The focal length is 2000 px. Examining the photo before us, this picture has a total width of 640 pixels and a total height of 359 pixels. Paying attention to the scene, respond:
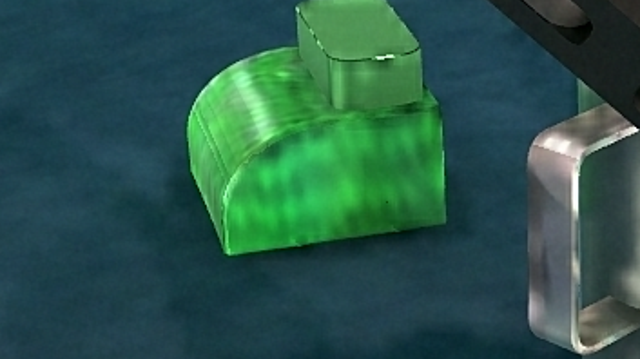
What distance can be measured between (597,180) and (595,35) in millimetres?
106

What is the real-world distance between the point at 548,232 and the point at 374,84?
0.517 ft

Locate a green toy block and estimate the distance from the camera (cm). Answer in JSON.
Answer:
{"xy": [285, 120], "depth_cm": 53.6}

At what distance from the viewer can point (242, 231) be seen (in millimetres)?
535

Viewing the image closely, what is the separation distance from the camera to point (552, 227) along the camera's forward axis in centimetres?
38.1

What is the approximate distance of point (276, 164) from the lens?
0.530m

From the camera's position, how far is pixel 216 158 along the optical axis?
1.804ft

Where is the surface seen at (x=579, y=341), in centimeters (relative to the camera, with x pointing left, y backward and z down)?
(-5.0, -38.7, 3.2)

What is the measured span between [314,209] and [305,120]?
0.079 ft

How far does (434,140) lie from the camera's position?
1.761 ft

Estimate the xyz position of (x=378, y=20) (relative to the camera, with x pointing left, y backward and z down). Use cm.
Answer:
(-1.6, -55.9, -4.4)

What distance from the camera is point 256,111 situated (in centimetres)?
54.9

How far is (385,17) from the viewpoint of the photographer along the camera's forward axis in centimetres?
56.2

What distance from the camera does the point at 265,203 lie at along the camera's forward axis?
533 mm
